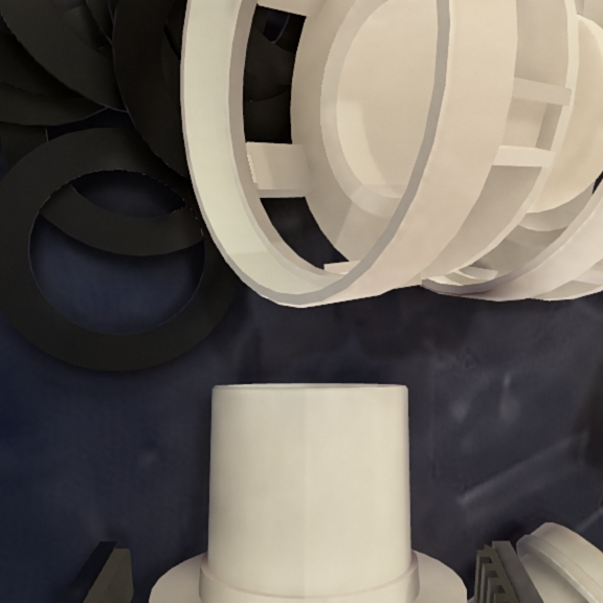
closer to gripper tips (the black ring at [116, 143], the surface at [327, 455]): the surface at [327, 455]
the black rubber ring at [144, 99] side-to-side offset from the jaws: left by 3.8 centimeters
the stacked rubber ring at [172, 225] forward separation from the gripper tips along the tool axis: 5.3 centimeters
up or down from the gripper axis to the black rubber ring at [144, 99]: up
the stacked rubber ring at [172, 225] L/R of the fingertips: left
